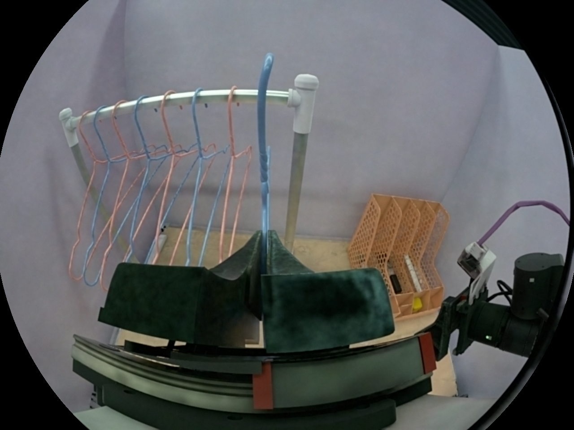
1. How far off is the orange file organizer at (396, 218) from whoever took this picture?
66.6cm or so.
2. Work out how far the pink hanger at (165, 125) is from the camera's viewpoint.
Around 22.6cm.
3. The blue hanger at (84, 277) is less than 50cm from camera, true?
yes
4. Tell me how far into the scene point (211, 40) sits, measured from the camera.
Depth: 35.7cm.
